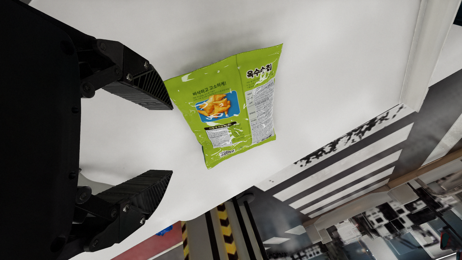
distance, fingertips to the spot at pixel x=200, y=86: 3.5 inches
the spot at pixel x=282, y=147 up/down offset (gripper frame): down by 1.0 inches
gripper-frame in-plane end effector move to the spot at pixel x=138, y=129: left by 3.8 inches, then up by 0.6 inches
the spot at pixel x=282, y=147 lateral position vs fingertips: right by 7.2 inches
